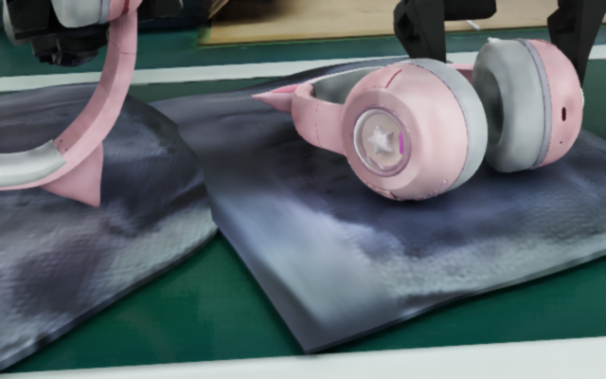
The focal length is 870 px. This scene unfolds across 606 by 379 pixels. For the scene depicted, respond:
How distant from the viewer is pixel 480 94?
0.605 metres

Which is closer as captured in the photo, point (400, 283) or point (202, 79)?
point (400, 283)

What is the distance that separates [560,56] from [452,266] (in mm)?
168

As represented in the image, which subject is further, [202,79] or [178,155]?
[202,79]

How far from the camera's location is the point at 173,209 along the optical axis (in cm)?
55.9

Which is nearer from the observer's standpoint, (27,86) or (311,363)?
(311,363)

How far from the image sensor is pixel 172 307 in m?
0.472

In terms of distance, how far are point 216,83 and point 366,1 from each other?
1.002ft

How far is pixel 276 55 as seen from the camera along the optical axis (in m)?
0.863

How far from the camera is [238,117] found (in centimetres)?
69.7

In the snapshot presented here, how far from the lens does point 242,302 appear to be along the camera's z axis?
474mm

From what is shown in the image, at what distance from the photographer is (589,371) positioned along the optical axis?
1.339 feet

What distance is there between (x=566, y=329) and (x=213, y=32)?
0.594 metres

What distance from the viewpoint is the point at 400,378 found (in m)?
0.409

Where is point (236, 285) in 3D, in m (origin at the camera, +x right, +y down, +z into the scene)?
(-0.038, 0.054, 0.489)

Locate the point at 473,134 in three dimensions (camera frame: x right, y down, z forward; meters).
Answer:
(0.103, -0.033, 0.523)

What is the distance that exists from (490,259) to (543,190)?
0.316 feet
